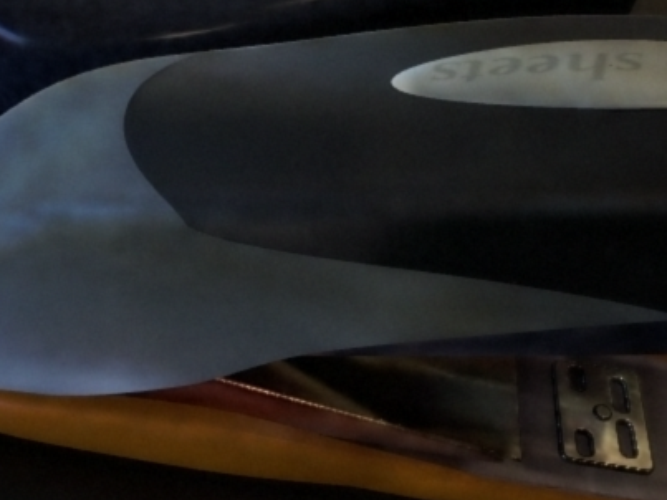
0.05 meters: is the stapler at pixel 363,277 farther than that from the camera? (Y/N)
Y
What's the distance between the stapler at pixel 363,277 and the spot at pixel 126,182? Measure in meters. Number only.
0.030
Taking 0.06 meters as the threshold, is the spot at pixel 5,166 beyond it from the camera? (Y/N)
Y
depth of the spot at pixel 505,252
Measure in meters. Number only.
0.099
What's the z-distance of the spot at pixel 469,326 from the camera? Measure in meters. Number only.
0.110
